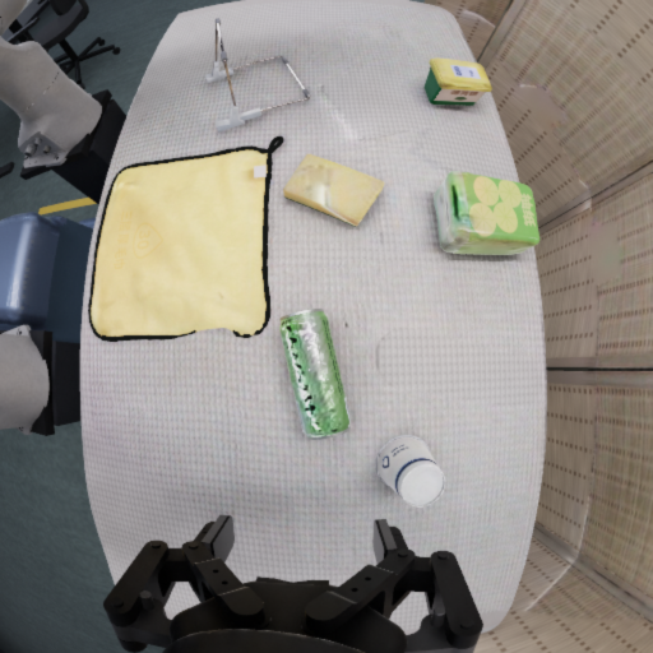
Distance of the green can at (322, 388) from the lens in centimetres? Just the number. Answer: 33.4
Distance of the white cup at (411, 455) from the lens in centimetres? Just the number. Answer: 32.8
Distance of the yellow towel at (168, 214) from the lens in centimetres? Just the number. Answer: 40.8
